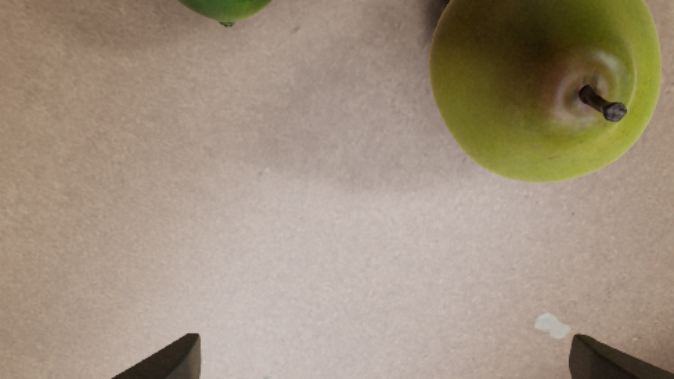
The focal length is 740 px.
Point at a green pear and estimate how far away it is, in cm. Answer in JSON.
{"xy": [543, 47], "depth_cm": 19.9}
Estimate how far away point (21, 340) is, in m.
0.35
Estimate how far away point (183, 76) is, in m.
0.28
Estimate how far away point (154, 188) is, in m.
0.31
